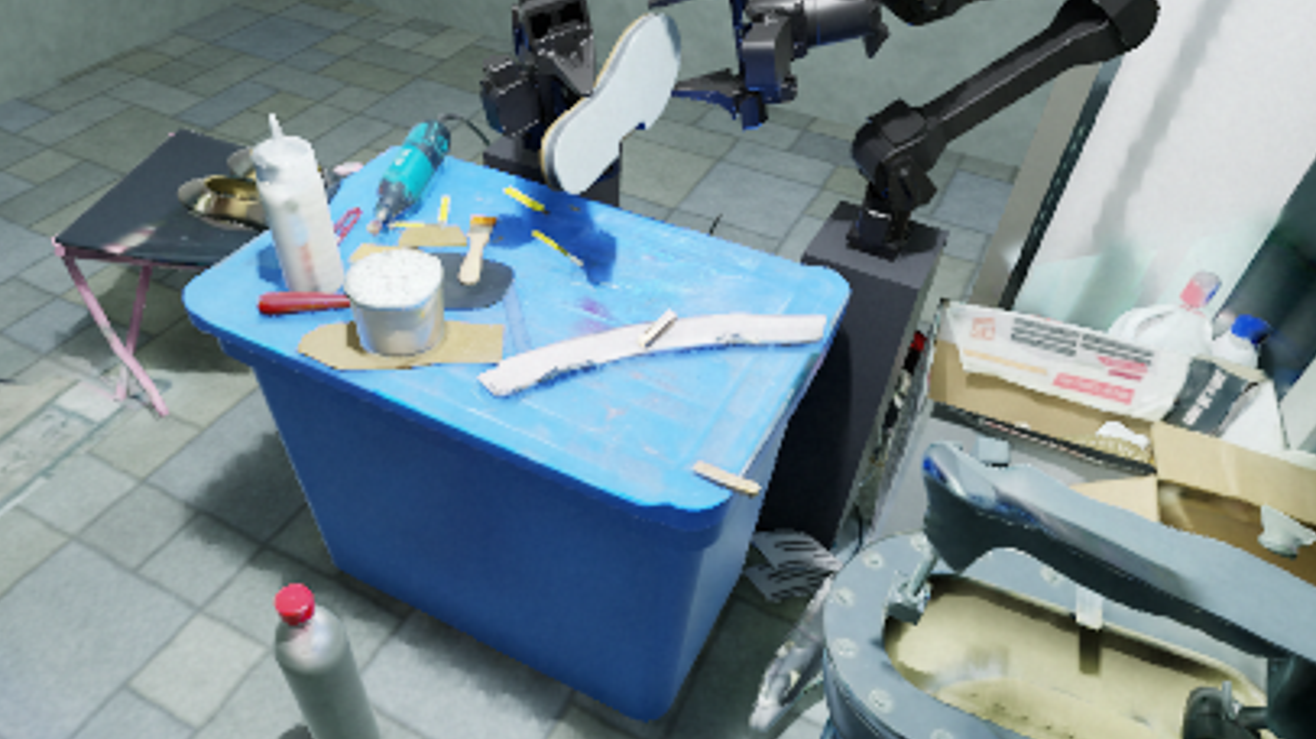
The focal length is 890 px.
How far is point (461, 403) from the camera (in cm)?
85.3
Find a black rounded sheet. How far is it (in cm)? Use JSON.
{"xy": [474, 299], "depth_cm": 96.1}
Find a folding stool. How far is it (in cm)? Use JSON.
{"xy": [147, 241], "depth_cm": 131.7}
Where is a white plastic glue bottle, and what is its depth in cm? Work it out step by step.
Location: (290, 231)
Edges: (272, 241), (333, 227)
Apparent size = √((333 - 272)² + (241 - 227)²) = 63 px
Real size ≈ 6.3 cm
Depth = focal length · real size / apparent size = 890 · 6.3 / 63 = 89.0 cm
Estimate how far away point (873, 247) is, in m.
1.043
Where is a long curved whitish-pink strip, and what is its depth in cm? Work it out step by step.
Location: (562, 358)
Edges: (477, 375), (825, 315)
Apparent size = √((825 - 477)² + (375 - 315)²) = 353 px
Real size ≈ 37.1 cm
Depth = focal length · real size / apparent size = 890 · 37.1 / 353 = 93.5 cm
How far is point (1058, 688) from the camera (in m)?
0.869
